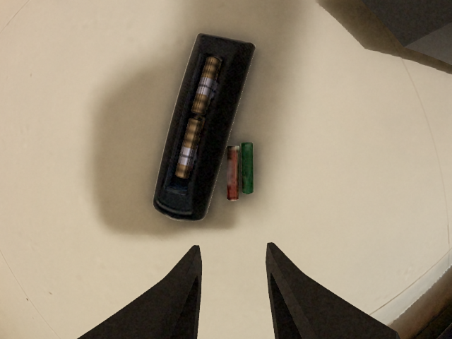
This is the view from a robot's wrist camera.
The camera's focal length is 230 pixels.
1. The slim black remote @ [204, 84], left of the hand or right of it?
left
2. distance gripper fingertips→the green small battery @ [246, 164]?
about 8.9 cm
3. Robot self-check: advance 4 cm in gripper direction; still short of the small red battery @ [231, 186]? True or false?
true
4. Given the gripper's current pointing direction, how far ahead of the fingertips is the slim black remote @ [204, 84]?
about 10.0 cm
